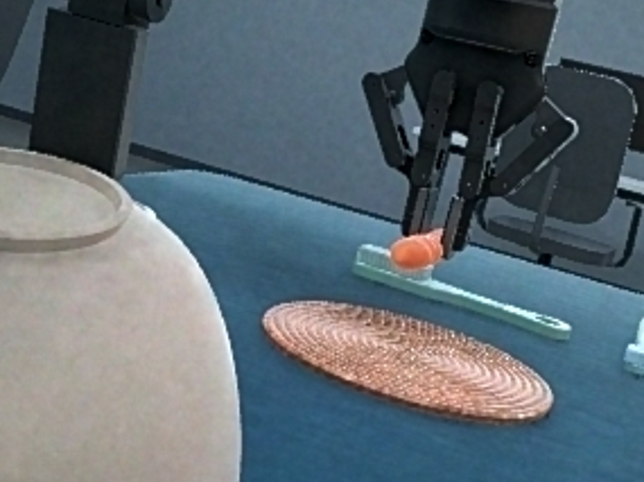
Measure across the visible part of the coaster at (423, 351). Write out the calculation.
Real size ≈ 15.5 cm
Edge pixels: (262, 320), (550, 403)
Apparent size = √((550 - 262)² + (403 - 320)²) = 300 px
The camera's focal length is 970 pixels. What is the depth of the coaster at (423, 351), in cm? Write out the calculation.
Distance = focal length × real size / apparent size = 970 × 15.5 / 300 = 50.1 cm
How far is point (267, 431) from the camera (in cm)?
38.6
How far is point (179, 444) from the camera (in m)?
0.178
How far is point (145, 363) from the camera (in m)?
0.174
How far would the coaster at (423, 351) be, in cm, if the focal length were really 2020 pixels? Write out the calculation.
Distance = focal length × real size / apparent size = 2020 × 15.5 / 300 = 104.4 cm
